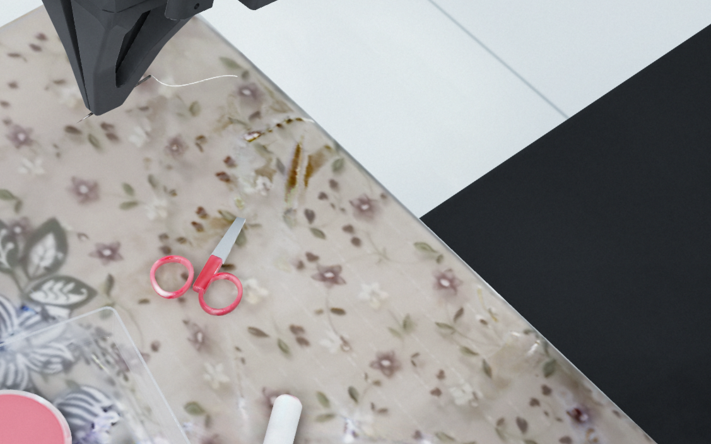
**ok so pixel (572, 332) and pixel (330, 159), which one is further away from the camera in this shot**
Pixel (572, 332).

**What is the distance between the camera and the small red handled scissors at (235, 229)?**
Approximately 76.5 cm.

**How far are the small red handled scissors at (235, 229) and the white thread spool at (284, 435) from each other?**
Approximately 10.3 cm.

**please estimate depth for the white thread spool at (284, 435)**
Approximately 69.9 cm.

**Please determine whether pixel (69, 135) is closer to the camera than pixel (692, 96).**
Yes.

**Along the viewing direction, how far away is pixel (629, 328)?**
Approximately 133.3 cm.

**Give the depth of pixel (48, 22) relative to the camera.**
Approximately 82.8 cm.

